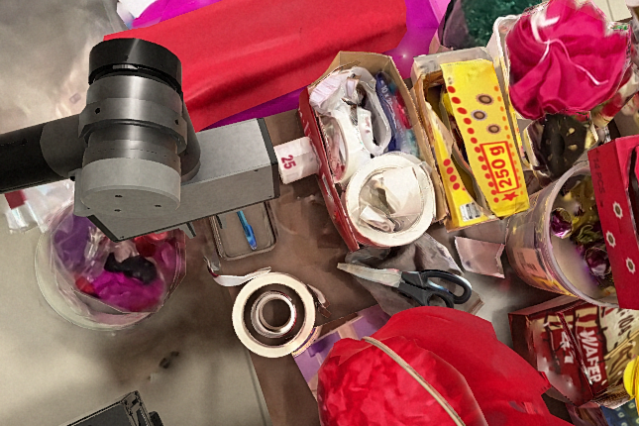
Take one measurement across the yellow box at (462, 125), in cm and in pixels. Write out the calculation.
True size ≈ 19.0 cm
Endpoints: (447, 63), (487, 221)
Size in the image = √((487 - 447)² + (221 - 63)²) = 163 px
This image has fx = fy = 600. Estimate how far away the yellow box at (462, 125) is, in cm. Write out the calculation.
Distance from the camera = focal length · true size / size in the image = 600 · 19.0 / 163 = 69.9 cm
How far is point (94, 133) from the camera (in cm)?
32.5
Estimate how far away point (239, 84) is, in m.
0.97
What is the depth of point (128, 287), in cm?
127.4
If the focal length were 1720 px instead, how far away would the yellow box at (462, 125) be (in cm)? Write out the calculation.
Distance from the camera = focal length · true size / size in the image = 1720 · 19.0 / 163 = 200.5 cm
